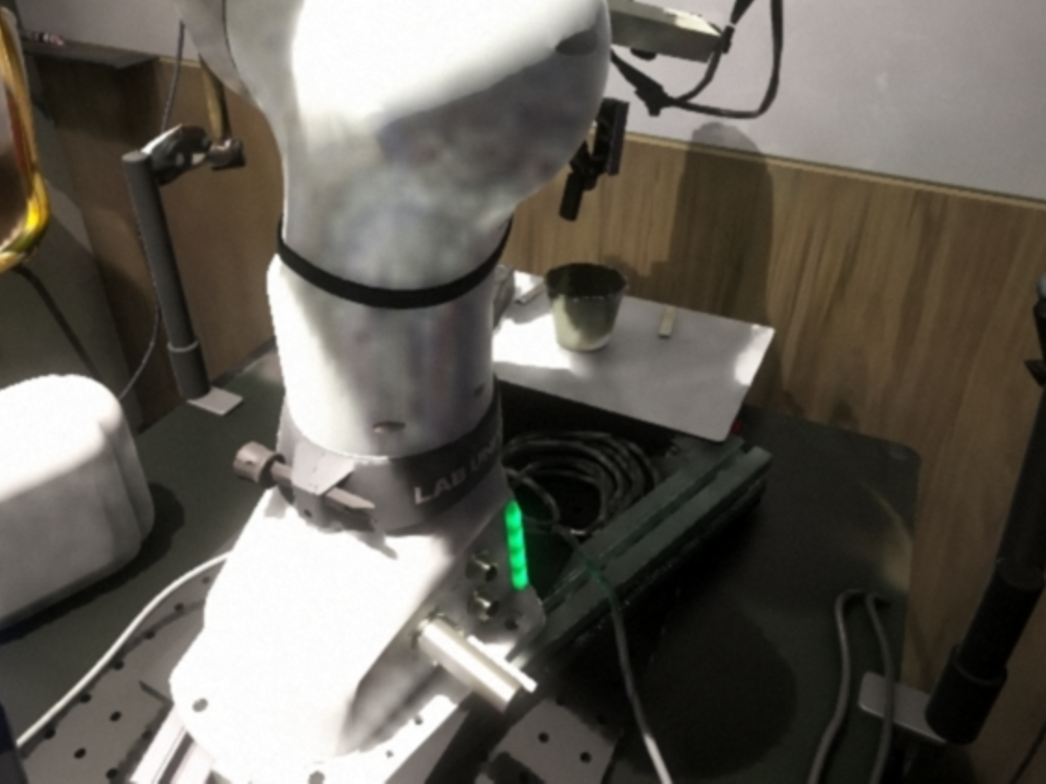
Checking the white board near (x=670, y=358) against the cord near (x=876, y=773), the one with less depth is the cord.
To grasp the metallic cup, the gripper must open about 6 cm.
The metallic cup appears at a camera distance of 70 cm.
